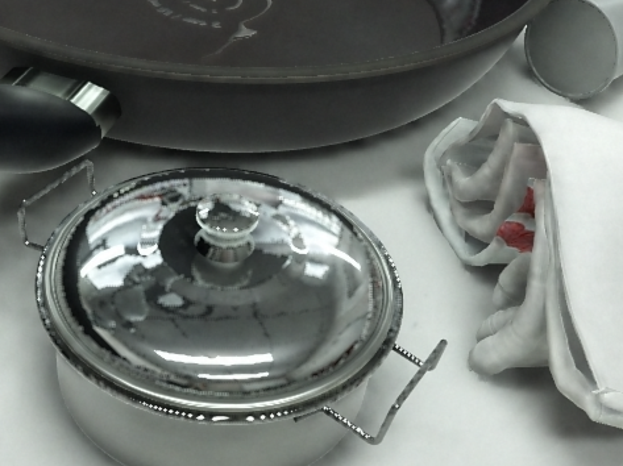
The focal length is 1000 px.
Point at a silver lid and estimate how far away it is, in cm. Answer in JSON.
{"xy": [182, 249], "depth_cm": 26.2}
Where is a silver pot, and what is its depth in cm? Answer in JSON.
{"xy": [192, 456], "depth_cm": 24.7}
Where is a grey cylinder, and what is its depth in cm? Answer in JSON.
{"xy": [572, 40], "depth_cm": 43.7}
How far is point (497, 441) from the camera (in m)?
0.282
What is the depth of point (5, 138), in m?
0.274
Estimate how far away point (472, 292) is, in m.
0.333
